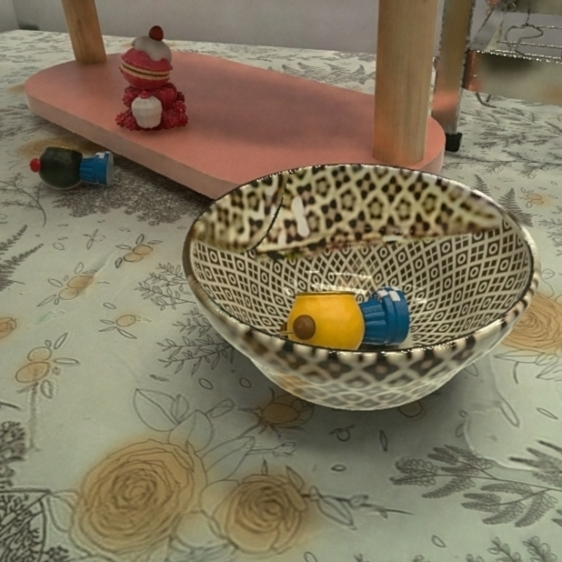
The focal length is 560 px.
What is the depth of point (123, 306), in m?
0.263
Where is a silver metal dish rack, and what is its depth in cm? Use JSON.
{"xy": [472, 64], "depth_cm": 37.9}
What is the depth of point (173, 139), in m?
0.365
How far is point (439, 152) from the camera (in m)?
0.342
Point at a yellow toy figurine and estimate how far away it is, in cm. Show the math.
Location: (333, 308)
Opposite edges: (282, 323), (409, 315)
Size in the image = sqrt((409 - 282)**2 + (323 - 315)**2) = 127 px
True size ~ 4.9 cm
Distance = focal length * true size / size in the image = 560 * 4.9 / 127 = 21.6 cm
